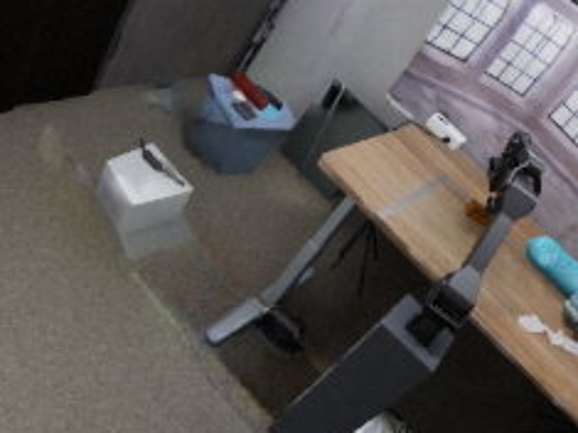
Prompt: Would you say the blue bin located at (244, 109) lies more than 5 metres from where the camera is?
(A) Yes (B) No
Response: B

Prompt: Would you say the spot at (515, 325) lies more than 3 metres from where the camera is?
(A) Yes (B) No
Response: B

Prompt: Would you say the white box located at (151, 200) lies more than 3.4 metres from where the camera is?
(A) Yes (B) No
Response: B

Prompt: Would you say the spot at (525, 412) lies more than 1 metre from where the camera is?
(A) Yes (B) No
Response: A

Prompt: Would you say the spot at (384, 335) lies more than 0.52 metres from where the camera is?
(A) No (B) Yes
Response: B

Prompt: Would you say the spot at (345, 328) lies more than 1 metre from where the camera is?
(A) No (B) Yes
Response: B

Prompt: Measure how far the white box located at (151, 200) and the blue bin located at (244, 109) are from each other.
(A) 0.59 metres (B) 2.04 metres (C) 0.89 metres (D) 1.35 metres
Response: A

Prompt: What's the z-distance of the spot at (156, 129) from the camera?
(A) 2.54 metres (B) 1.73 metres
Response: A

